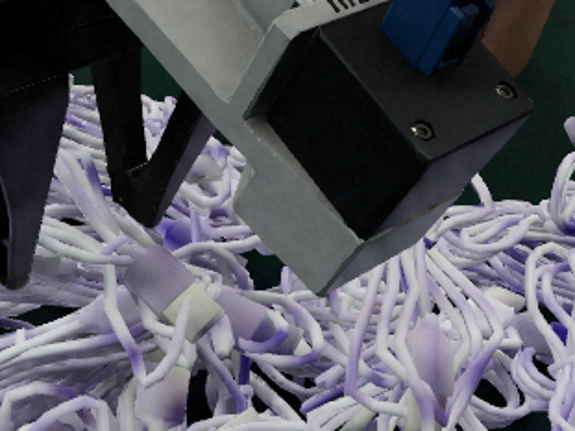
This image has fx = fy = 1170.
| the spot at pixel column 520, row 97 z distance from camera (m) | 0.198 |
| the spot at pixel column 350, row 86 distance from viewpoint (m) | 0.187 |
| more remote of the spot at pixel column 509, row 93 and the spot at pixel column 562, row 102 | spot at pixel column 562, row 102 |
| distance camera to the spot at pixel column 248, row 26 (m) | 0.216 |
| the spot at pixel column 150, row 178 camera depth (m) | 0.303 |
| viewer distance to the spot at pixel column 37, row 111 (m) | 0.232 |
